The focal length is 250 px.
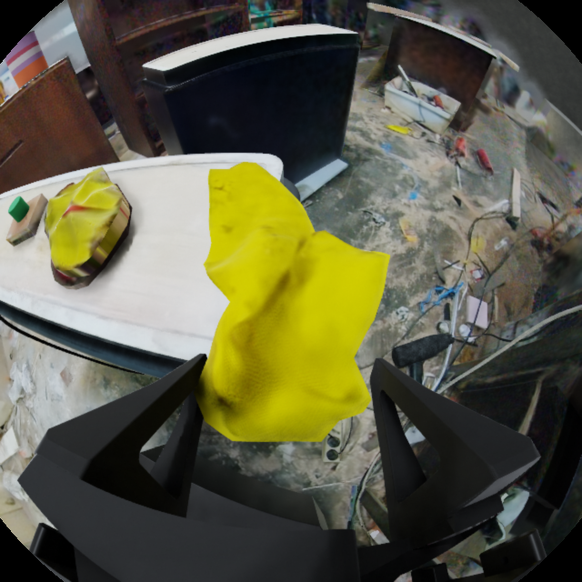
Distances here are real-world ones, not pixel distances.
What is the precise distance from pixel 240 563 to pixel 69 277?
0.259 m

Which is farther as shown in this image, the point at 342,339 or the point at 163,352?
the point at 163,352

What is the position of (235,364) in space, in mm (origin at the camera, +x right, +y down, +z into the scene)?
(-20, 27, 88)

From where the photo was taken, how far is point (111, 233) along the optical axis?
0.177 metres

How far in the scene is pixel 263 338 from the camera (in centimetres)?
9.5

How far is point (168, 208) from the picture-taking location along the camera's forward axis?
0.214 metres

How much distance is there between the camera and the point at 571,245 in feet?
2.505

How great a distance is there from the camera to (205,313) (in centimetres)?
17.4

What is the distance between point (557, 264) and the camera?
33.65 inches

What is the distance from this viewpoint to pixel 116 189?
0.640 ft

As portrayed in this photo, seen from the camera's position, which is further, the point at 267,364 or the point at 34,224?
the point at 34,224

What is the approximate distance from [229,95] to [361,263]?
69.9 centimetres

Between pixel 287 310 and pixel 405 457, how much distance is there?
7.8 centimetres

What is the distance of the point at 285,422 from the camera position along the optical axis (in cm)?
8.8

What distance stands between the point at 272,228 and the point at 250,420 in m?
0.092

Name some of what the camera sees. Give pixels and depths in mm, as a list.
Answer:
- white topped black counter [261,95]: 603 mm
- wooden block [36,206]: 209 mm
- yellow cloth [276,267]: 110 mm
- black heat gun [432,343]: 775 mm
- hose [572,310]: 274 mm
- white rectangular container [402,95]: 1251 mm

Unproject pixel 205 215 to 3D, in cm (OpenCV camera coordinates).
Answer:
(-7.5, -6.6, 20.9)

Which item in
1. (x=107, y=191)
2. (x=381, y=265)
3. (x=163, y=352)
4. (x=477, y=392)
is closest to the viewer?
(x=381, y=265)
